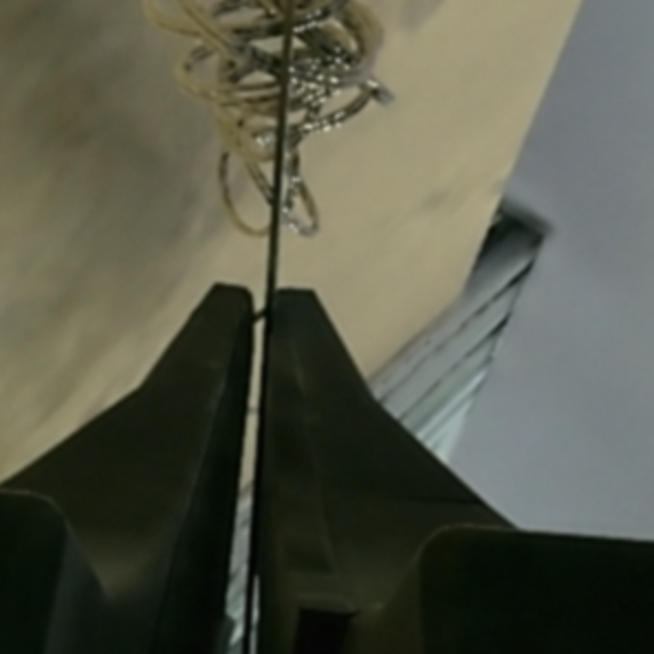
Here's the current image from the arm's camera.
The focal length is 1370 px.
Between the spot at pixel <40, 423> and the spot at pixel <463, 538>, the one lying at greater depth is the spot at pixel <40, 423>.
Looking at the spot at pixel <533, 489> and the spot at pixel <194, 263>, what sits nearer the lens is the spot at pixel <194, 263>.
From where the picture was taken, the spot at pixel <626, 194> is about 501 millimetres away.
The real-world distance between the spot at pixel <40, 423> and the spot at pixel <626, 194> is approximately 288 millimetres.
